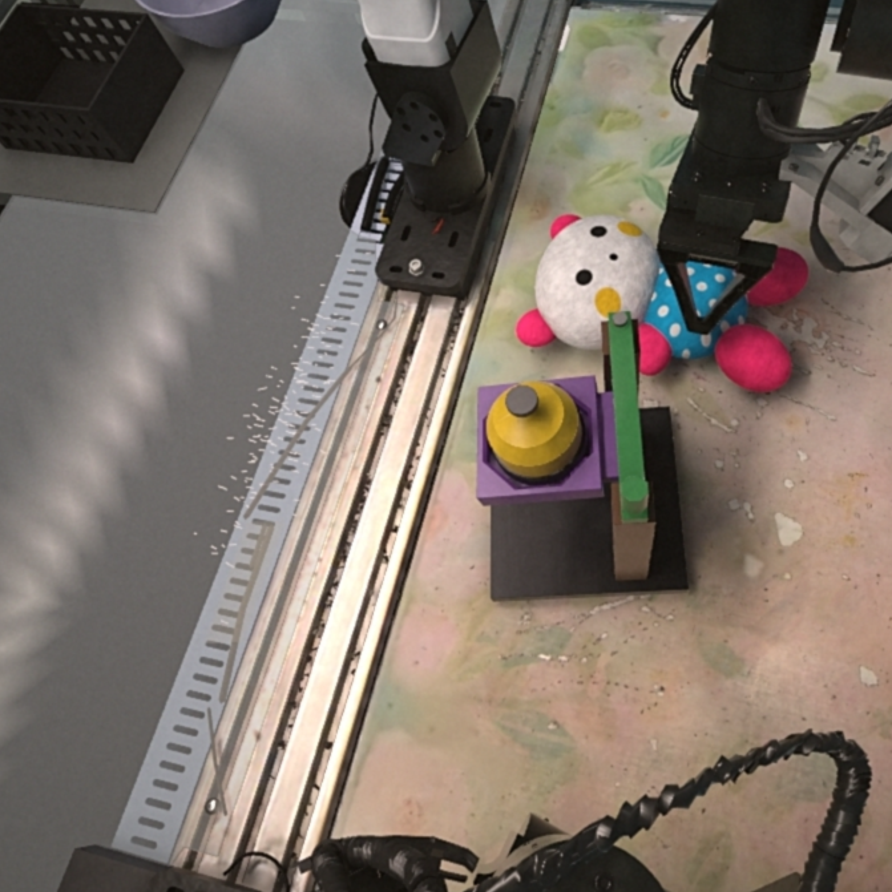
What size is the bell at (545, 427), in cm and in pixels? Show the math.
True size ≈ 5.0 cm
Opposite edges: (493, 454), (579, 411)
Size in the image = √((579 − 493)² + (454 − 411)²) = 96 px
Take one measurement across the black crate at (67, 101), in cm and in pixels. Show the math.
True size ≈ 13.6 cm
Opposite edges: (60, 155), (77, 8)
Size in the image = √((77 − 60)² + (155 − 8)²) = 148 px
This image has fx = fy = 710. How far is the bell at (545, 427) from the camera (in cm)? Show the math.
Depth = focal length × true size / size in the image = 710 × 5.0 / 96 = 37.0 cm
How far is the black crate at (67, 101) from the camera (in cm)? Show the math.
Depth = focal length × true size / size in the image = 710 × 13.6 / 148 = 65.2 cm
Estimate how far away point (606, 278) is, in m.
0.487
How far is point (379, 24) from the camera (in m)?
0.427
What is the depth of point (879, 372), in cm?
51.1
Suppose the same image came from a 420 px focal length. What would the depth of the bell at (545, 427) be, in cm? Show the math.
Depth = focal length × true size / size in the image = 420 × 5.0 / 96 = 21.9 cm
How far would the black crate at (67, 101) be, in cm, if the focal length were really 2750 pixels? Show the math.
Depth = focal length × true size / size in the image = 2750 × 13.6 / 148 = 252.7 cm
